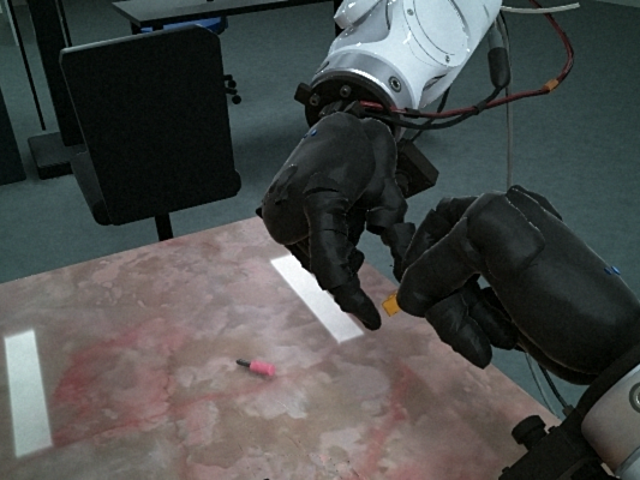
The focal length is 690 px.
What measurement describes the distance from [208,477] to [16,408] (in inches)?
9.87

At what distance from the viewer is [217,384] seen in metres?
0.762

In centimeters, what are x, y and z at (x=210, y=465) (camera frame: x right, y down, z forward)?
(-10.4, 21.4, 65.9)

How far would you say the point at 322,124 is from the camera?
0.479m

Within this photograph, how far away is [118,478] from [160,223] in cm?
164.8

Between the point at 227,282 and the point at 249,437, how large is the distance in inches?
11.98

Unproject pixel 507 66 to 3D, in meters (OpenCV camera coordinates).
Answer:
(0.164, -0.152, 0.599)

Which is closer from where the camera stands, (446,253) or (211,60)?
(446,253)

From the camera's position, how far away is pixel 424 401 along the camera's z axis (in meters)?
0.714

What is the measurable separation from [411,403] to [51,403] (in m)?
0.389

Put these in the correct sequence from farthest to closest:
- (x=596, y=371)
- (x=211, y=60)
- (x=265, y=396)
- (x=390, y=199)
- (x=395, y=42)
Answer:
(x=211, y=60) > (x=265, y=396) > (x=395, y=42) > (x=390, y=199) > (x=596, y=371)

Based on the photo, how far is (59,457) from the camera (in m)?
0.682

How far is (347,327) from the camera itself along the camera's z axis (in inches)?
33.07

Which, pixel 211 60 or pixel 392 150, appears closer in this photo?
pixel 392 150

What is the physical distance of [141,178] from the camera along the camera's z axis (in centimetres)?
191.5

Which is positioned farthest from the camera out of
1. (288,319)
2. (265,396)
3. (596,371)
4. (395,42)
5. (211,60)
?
(211,60)

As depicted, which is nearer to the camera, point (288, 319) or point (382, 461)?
point (382, 461)

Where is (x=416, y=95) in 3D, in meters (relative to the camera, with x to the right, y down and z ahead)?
(0.072, -0.108, 0.513)

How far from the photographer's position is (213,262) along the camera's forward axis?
3.300 ft

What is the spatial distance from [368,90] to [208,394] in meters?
0.411

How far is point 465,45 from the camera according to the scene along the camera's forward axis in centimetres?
55.4

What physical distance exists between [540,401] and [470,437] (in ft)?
3.909

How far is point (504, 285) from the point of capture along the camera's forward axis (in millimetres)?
305
